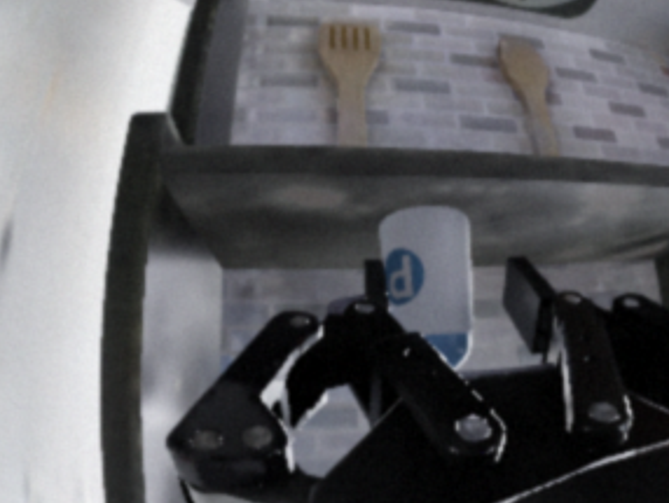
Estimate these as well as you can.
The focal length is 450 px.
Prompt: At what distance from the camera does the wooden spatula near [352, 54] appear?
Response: 28.4 cm.

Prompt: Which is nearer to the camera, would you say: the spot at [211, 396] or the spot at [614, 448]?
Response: The spot at [614, 448].

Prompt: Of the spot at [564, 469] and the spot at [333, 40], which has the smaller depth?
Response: The spot at [564, 469].

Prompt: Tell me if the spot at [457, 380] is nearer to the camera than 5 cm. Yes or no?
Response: No.

